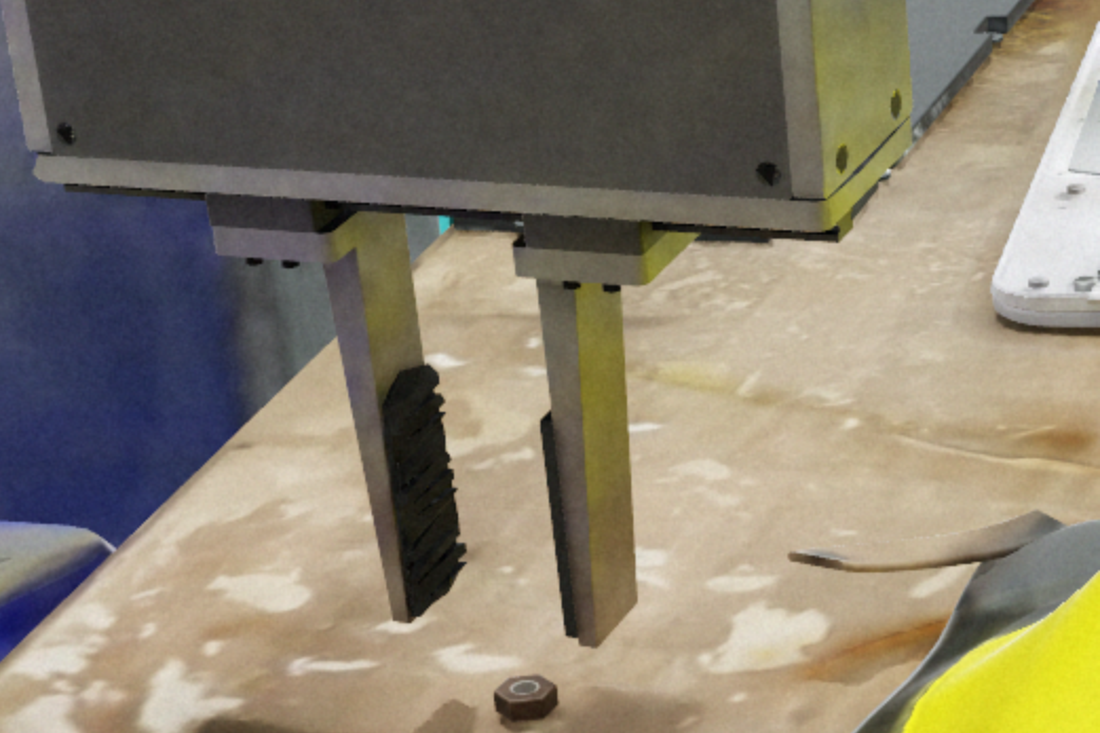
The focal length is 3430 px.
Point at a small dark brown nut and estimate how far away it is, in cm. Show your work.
Pixel: (543, 696)
Edges: (494, 701), (557, 695)
Size in the image = √((557 − 494)² + (701 − 695)²) = 63 px
Real size ≈ 1.3 cm
Distance = focal length × real size / size in the image = 3430 × 1.3 / 63 = 70.8 cm
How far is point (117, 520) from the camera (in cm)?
114.0
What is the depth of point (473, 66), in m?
0.606
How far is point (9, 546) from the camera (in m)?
0.844
